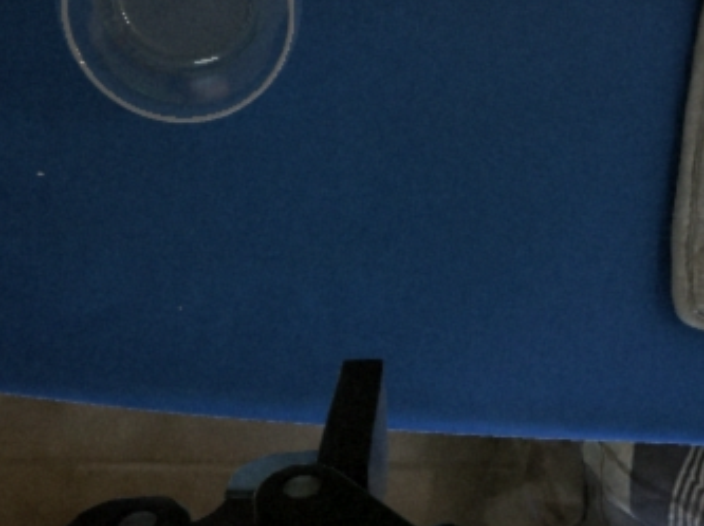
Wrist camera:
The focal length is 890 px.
Q1. distance left right from fingers to the spot at <36, 159>? No need to be exact.
A1. Estimate: 21 cm to the left.

Q2. Along the approach vector, what's the offset from the TCP to the spot at <36, 159>? No need to be exact.
A2. Roughly 22 cm.

